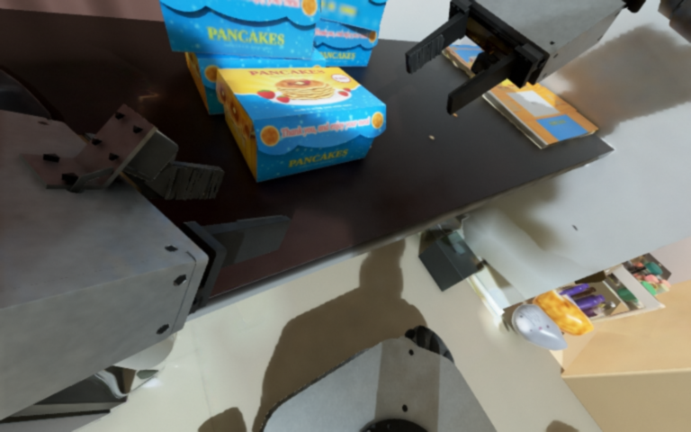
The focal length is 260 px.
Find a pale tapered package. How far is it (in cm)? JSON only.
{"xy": [545, 331], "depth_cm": 92.1}
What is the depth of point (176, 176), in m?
0.194
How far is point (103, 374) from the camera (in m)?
0.492
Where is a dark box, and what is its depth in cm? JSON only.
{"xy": [453, 262], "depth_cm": 100.1}
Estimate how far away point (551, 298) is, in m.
1.018
